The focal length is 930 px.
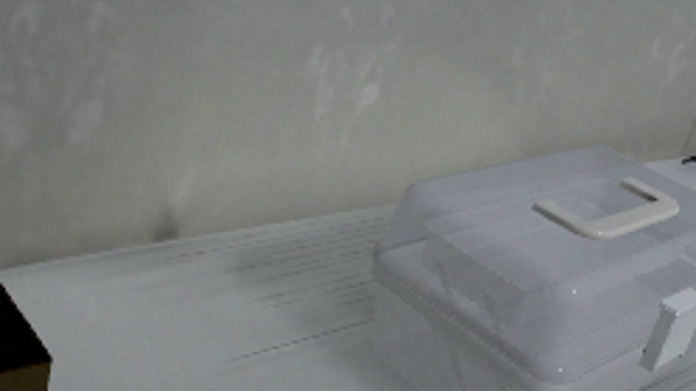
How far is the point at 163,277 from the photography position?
0.658 meters

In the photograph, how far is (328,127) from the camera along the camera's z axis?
2.542ft

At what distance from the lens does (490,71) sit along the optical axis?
898 mm

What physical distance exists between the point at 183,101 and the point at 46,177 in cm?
11.0

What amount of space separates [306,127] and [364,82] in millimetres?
67

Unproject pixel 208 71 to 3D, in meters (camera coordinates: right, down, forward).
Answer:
(-0.100, -0.089, 0.658)

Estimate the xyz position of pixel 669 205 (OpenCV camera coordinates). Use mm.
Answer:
(219, 6, 648)

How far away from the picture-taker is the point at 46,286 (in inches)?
24.14

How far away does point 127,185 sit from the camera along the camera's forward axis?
25.85 inches

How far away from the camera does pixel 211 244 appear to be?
2.348 feet

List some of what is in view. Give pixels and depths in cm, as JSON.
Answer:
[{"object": "translucent plastic box", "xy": [599, 249], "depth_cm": 56.7}]

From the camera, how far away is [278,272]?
704mm

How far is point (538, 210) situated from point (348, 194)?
0.270m

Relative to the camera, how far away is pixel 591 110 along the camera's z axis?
1.063 metres
